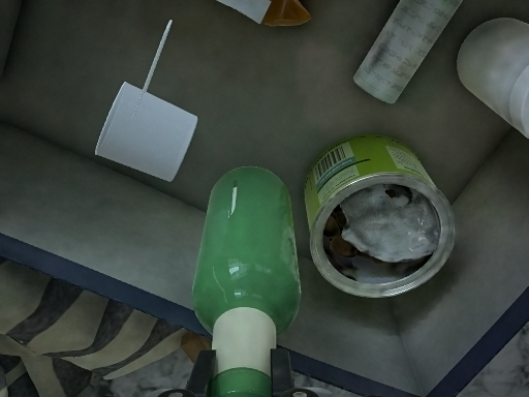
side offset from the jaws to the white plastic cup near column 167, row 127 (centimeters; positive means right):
-5
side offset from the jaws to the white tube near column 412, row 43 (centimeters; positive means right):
+9
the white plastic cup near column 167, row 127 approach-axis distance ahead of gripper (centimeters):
11
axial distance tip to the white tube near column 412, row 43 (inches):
4
